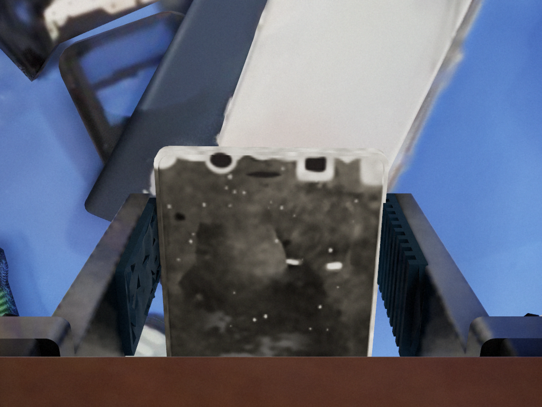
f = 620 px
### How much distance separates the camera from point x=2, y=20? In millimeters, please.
205 millimeters.

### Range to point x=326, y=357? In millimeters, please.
86 millimeters.

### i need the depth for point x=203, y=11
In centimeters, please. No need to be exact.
20 centimeters.

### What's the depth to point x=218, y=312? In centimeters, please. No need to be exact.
18 centimeters.

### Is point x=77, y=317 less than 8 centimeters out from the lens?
No.

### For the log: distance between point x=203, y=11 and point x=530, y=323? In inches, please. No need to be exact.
6 inches.

